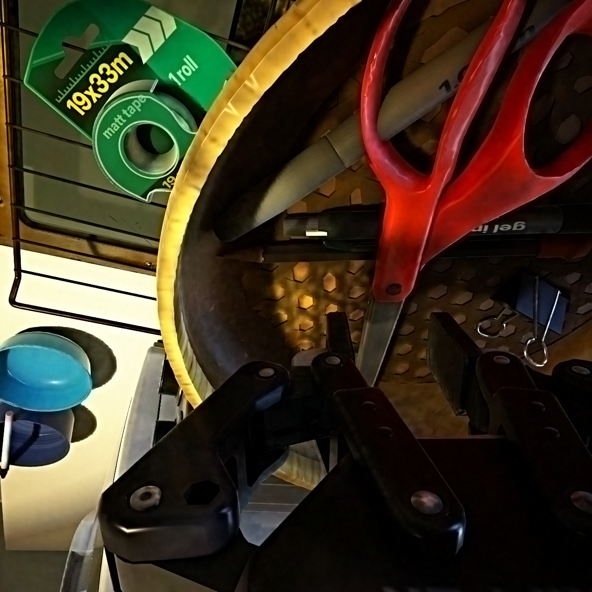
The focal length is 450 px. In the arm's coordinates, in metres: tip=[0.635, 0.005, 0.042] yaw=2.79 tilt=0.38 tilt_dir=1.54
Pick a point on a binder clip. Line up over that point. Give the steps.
Binder clip: pixel (515, 294)
Going straight down, the gripper lands at: (369, 298)
Error right in the image: about 0.075 m
Error up in the image: about -0.016 m
Image right, in the arm's axes = (cos(yaw), sin(yaw)) = (cos(2.79), sin(2.79)) = (-0.939, 0.344)
Image up, in the arm's axes = (-sin(yaw), cos(yaw)) = (-0.344, -0.939)
Move = error right * image right + error up * image up = 0.075 * (-0.939, 0.344) + (-0.016) * (-0.344, -0.939) = (-0.065, 0.041) m
Goal = tip + move = (0.635, 0.005) + (-0.065, 0.041) = (0.570, 0.046) m
Length of the move = sqrt((-0.065)^2 + 0.041^2) = 0.077 m
Lined up already (within 0.02 m)? 0.077 >= 0.02, so no
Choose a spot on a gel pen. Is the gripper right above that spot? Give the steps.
Gel pen: pixel (331, 224)
Going straight down, the gripper lands at: (369, 298)
Error right in the image: about -0.016 m
Error up in the image: about 0.036 m
Image right, in the arm's axes = (cos(yaw), sin(yaw)) = (cos(2.79), sin(2.79)) = (-0.939, 0.344)
Image up, in the arm's axes = (-sin(yaw), cos(yaw)) = (-0.344, -0.939)
Move = error right * image right + error up * image up = -0.016 * (-0.939, 0.344) + 0.036 * (-0.344, -0.939) = (0.003, -0.039) m
Goal = tip + move = (0.635, 0.005) + (0.003, -0.039) = (0.638, -0.034) m
Length of the move = sqrt(0.003^2 + (-0.039)^2) = 0.039 m
Lined up (within 0.02 m)? 0.039 >= 0.02, so no
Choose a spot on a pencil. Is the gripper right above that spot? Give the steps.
Pencil: pixel (561, 249)
Going straight down, the gripper lands at: (369, 298)
Error right in the image: about 0.082 m
Error up in the image: about 0.014 m
Image right, in the arm's axes = (cos(yaw), sin(yaw)) = (cos(2.79), sin(2.79)) = (-0.939, 0.344)
Image up, in the arm's axes = (-sin(yaw), cos(yaw)) = (-0.344, -0.939)
Move = error right * image right + error up * image up = 0.082 * (-0.939, 0.344) + 0.014 * (-0.344, -0.939) = (-0.082, 0.015) m
Goal = tip + move = (0.635, 0.005) + (-0.082, 0.015) = (0.553, 0.020) m
Length of the move = sqrt((-0.082)^2 + 0.015^2) = 0.083 m
Lined up (within 0.02 m)? 0.083 >= 0.02, so no
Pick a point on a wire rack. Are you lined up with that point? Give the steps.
Wire rack: pixel (11, 126)
Going straight down, the gripper lands at: (369, 298)
Error right in the image: about -0.176 m
Error up in the image: about 0.032 m
Image right, in the arm's axes = (cos(yaw), sin(yaw)) = (cos(2.79), sin(2.79)) = (-0.939, 0.344)
Image up, in the arm's axes = (-sin(yaw), cos(yaw)) = (-0.344, -0.939)
Move = error right * image right + error up * image up = -0.176 * (-0.939, 0.344) + 0.032 * (-0.344, -0.939) = (0.154, -0.091) m
Goal = tip + move = (0.635, 0.005) + (0.154, -0.091) = (0.789, -0.086) m
Length of the move = sqrt(0.154^2 + (-0.091)^2) = 0.179 m
Lined up (within 0.02 m)? 0.179 >= 0.02, so no
